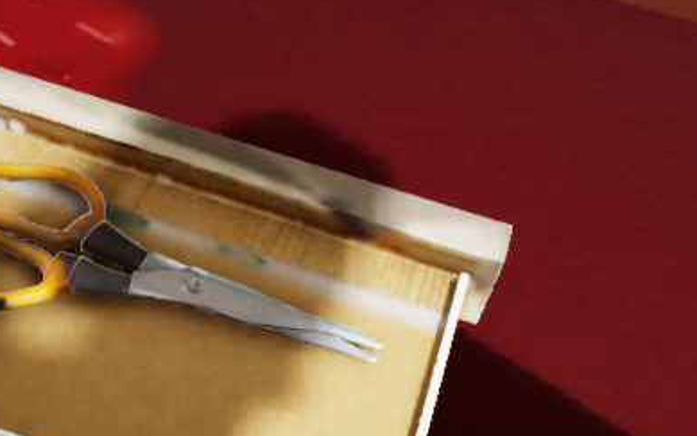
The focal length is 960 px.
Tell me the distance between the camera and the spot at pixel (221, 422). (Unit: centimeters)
31.0
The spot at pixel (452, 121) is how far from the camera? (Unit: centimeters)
89.9
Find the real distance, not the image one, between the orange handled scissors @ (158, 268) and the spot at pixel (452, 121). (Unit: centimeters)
59.3
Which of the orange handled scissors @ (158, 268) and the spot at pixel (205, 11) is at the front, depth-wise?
orange handled scissors @ (158, 268)
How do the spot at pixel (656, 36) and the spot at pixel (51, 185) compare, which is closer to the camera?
spot at pixel (51, 185)
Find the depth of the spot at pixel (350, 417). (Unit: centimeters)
31.8
